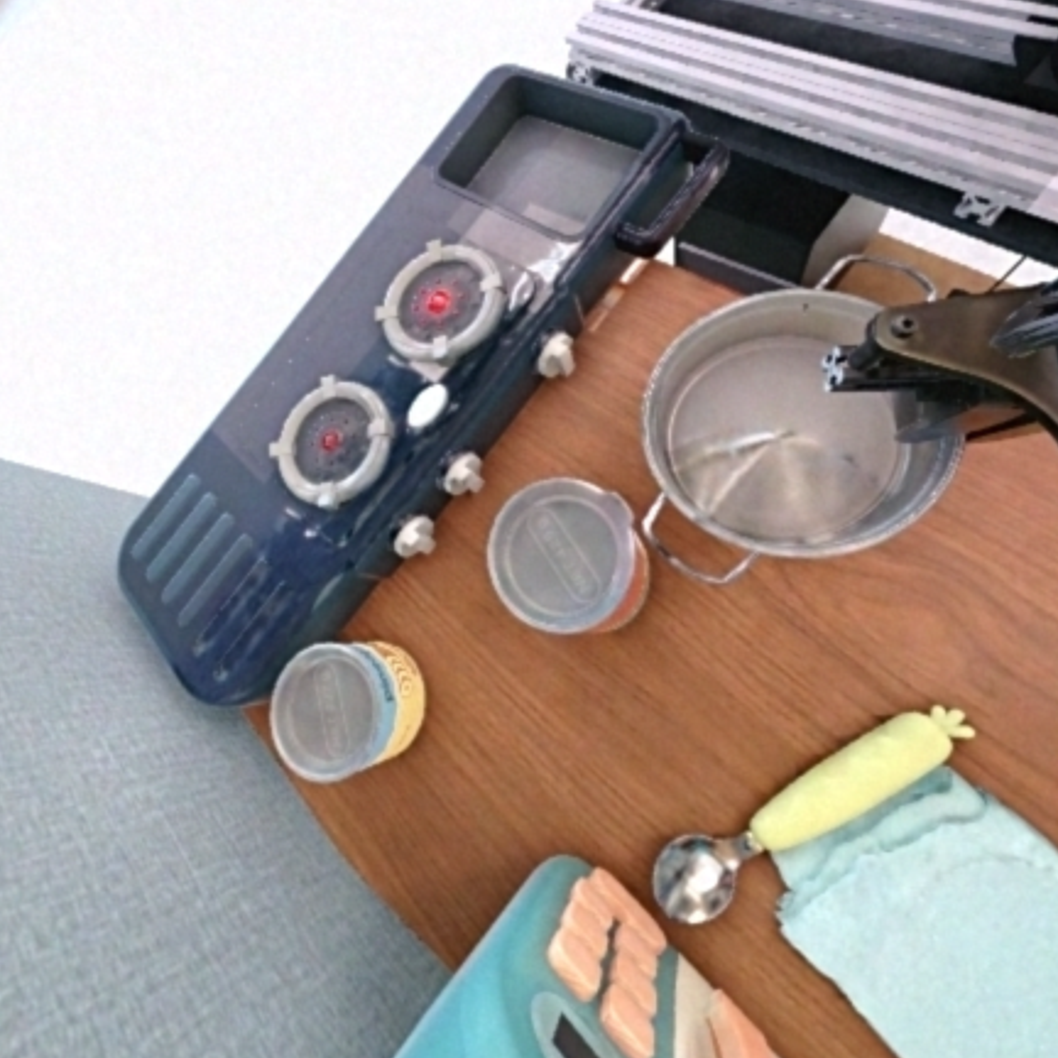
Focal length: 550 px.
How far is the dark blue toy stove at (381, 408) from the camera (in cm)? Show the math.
True size ≈ 46.7 cm
Opposite edges: (173, 673), (627, 95)
Size in pixels = sqrt((627 - 173)^2 + (673 - 95)^2) = 735 px
Depth = focal length * true size / size in pixels = 550 * 46.7 / 735 = 34.9 cm
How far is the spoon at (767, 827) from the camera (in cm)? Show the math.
True size ≈ 14.9 cm
Opposite edges: (658, 902), (942, 709)
Size in pixels = sqrt((942 - 658)^2 + (902 - 709)^2) = 343 px
Depth = focal length * true size / size in pixels = 550 * 14.9 / 343 = 23.9 cm
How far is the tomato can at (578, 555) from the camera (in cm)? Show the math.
True size ≈ 7.2 cm
Opposite edges: (487, 555), (645, 555)
Size in pixels = 645 - 487 = 158 px
Depth = focal length * true size / size in pixels = 550 * 7.2 / 158 = 25.1 cm
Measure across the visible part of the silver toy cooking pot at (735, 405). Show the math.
True size ≈ 10.0 cm
Opposite edges: (760, 294), (827, 555)
Size in pixels = sqrt((827 - 760)^2 + (555 - 294)^2) = 269 px
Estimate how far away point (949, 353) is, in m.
0.130
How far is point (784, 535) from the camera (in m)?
0.214
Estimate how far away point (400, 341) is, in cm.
34.1
